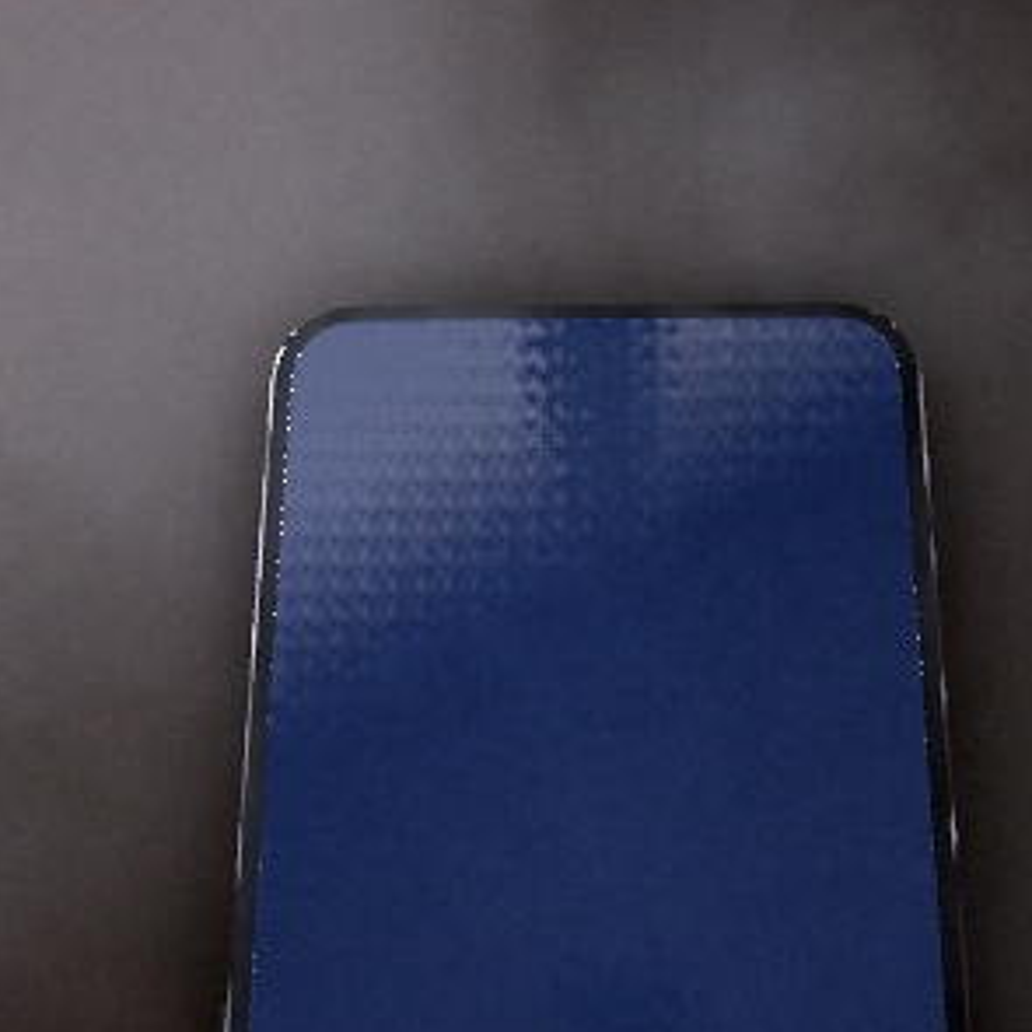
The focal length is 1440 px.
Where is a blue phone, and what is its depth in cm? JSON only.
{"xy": [519, 890], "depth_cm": 14.6}
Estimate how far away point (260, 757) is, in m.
0.150
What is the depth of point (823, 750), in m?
0.150
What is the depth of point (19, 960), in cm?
15.3
